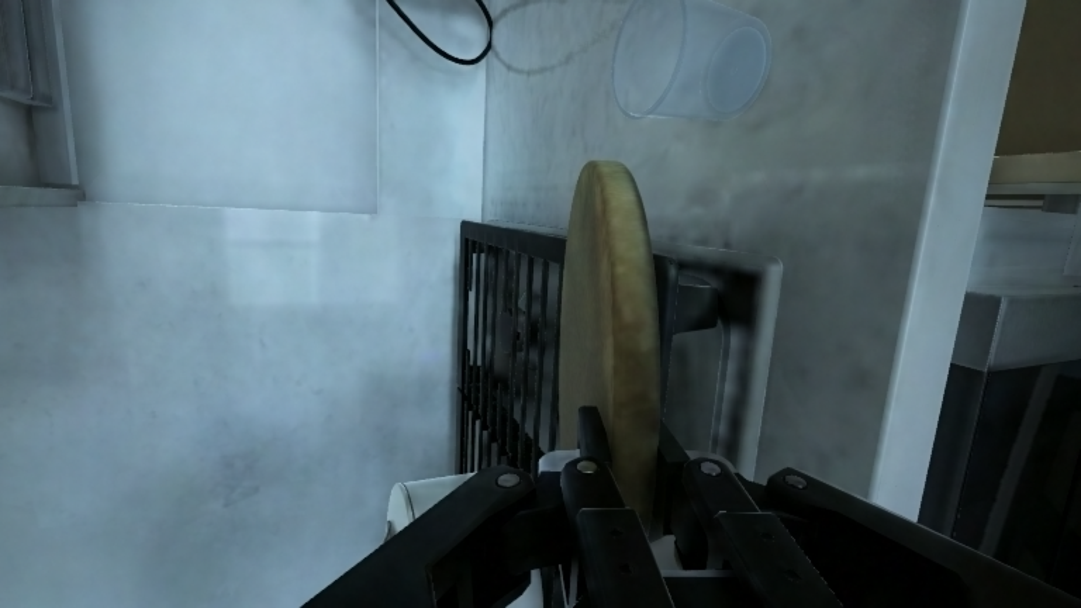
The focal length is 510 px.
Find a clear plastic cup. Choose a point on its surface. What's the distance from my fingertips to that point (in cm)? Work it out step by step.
Where the fingertips would meet: pixel (615, 432), depth ~ 16.8 cm
Clear plastic cup: pixel (708, 78), depth ~ 26.2 cm
Ahead = object depth - fingertip depth = 26.2 - 16.8 = 9.4 cm
Right of the fingertips ~ 6.2 cm
Down from the fingertips ~ -15.9 cm
Total distance = sqrt(ahead**2 + right**2 + down**2) = sqrt(9.4**2 + 6.2**2 + (-15.9)**2) = 19.5 cm
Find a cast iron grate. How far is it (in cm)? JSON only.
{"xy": [517, 238], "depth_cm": 50.9}
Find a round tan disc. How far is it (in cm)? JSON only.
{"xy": [600, 241], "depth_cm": 16.6}
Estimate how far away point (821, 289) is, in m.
0.252
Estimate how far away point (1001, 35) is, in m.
0.203
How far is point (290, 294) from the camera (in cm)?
69.3
